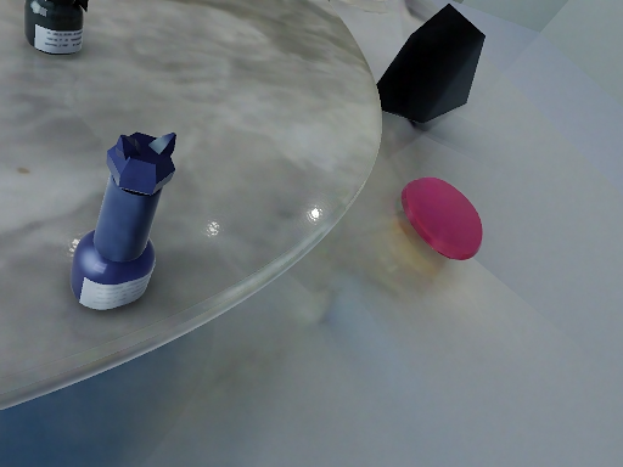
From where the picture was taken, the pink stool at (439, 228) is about 829 millimetres away.
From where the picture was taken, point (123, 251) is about 172 millimetres away.
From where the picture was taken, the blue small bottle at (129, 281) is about 185 millimetres away.
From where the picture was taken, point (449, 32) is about 1279 millimetres away.
